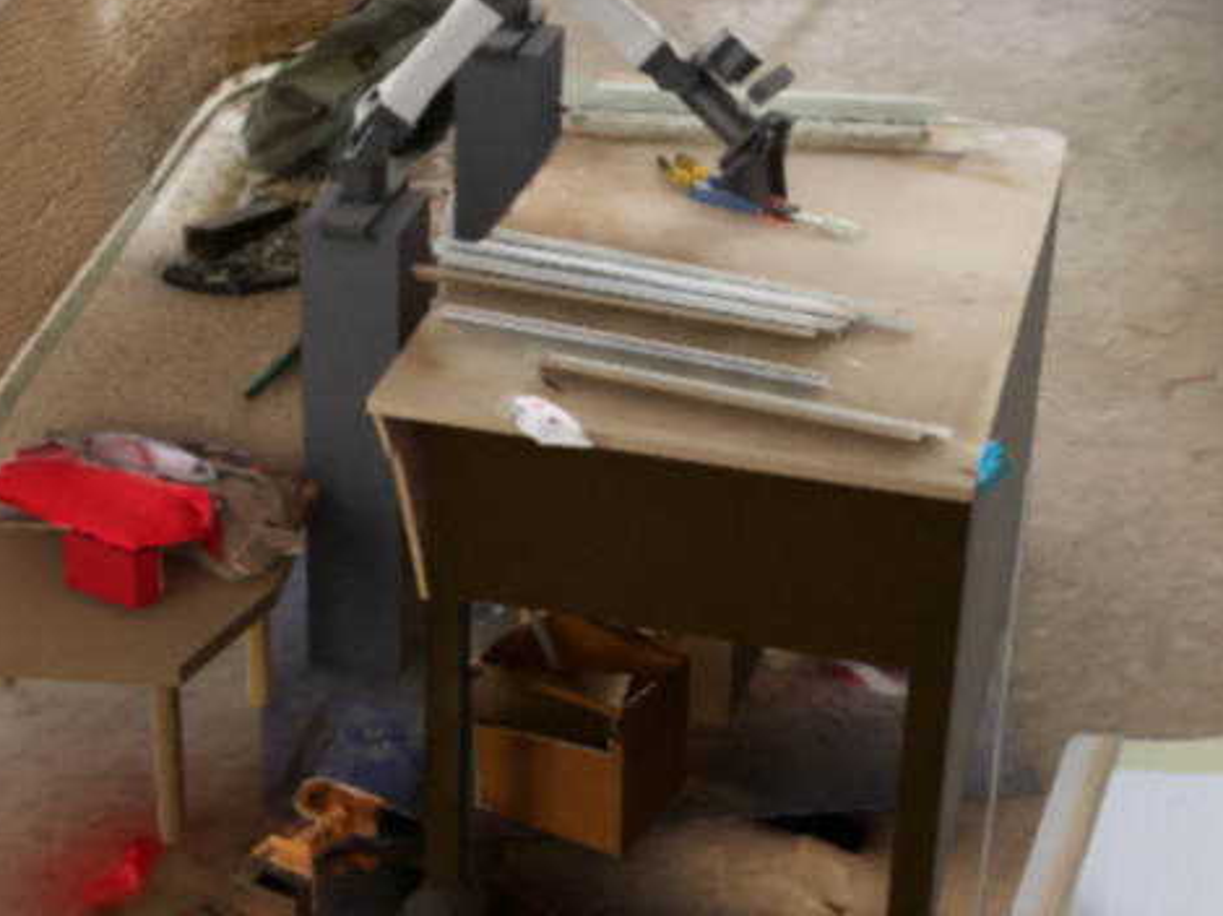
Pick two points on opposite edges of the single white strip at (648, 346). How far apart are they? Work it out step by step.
Actual size ~ 50.8 cm
Endpoints: (439, 307), (829, 381)
Size in pixels = sqrt((829 - 439)**2 + (381 - 307)**2) = 397 px
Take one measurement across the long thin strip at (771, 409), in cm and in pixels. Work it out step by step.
Actual size ~ 49.2 cm
Endpoints: (533, 361), (925, 441)
Size in pixels = sqrt((925 - 533)**2 + (441 - 361)**2) = 400 px
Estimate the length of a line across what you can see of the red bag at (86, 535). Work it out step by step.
Actual size ~ 16.5 cm
Endpoints: (70, 587), (109, 468)
Size in pixels = sqrt((109 - 70)**2 + (587 - 468)**2) = 125 px
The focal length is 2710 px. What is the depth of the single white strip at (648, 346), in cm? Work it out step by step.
Depth = focal length * actual size / size in pixels = 2710 * 50.8 / 397 = 346.8 cm
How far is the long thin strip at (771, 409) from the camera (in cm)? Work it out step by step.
Depth = focal length * actual size / size in pixels = 2710 * 49.2 / 400 = 333.3 cm
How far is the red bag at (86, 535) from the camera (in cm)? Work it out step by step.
Depth = focal length * actual size / size in pixels = 2710 * 16.5 / 125 = 357.7 cm
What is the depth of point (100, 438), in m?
3.716
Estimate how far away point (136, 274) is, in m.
4.378
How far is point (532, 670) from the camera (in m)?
3.583
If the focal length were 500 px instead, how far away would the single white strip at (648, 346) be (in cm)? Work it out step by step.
Depth = focal length * actual size / size in pixels = 500 * 50.8 / 397 = 64.0 cm
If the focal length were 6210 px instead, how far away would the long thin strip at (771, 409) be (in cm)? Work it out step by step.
Depth = focal length * actual size / size in pixels = 6210 * 49.2 / 400 = 763.8 cm
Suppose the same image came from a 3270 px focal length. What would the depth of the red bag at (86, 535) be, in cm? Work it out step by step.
Depth = focal length * actual size / size in pixels = 3270 * 16.5 / 125 = 431.6 cm
